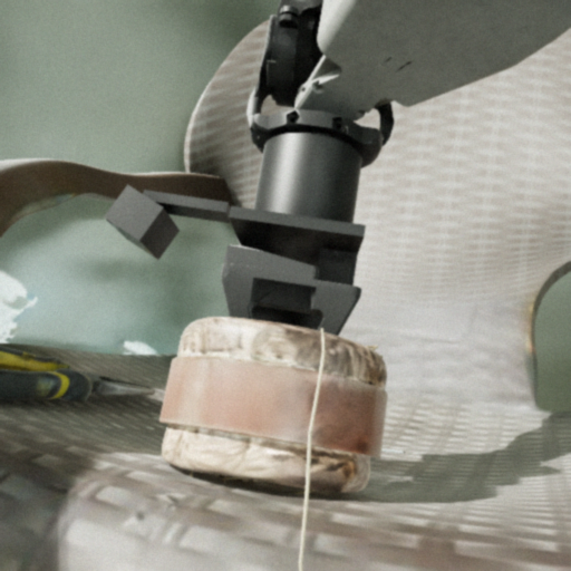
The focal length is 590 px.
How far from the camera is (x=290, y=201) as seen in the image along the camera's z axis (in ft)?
1.002

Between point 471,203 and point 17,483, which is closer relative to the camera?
point 17,483

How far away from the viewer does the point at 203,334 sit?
0.810 feet

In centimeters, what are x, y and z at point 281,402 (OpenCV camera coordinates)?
(-0.2, 4.5, 22.5)

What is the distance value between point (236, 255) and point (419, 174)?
0.479 meters

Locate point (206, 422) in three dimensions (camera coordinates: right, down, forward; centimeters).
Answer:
(-3.1, 5.3, 22.9)

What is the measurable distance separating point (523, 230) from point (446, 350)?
157 mm

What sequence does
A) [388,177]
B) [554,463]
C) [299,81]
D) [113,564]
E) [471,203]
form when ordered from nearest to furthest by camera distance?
[113,564]
[299,81]
[554,463]
[471,203]
[388,177]

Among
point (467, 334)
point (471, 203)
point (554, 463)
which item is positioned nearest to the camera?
point (554, 463)

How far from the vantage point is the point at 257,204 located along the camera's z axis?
1.053 feet

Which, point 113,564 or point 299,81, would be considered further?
point 299,81

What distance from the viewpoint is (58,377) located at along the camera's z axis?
0.380 metres

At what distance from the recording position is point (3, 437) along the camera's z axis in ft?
0.865

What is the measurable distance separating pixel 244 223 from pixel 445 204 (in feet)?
1.450

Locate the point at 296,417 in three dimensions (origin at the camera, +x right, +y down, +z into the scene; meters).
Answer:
(0.004, 0.051, 0.224)

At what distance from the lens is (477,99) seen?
72.0cm

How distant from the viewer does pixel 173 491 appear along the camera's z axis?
220 millimetres

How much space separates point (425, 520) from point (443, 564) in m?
0.031

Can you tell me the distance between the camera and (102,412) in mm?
408

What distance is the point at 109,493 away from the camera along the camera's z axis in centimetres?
21.8

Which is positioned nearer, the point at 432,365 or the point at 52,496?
the point at 52,496

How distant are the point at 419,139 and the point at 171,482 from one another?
0.601 meters

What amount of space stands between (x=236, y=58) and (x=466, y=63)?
20.93 inches
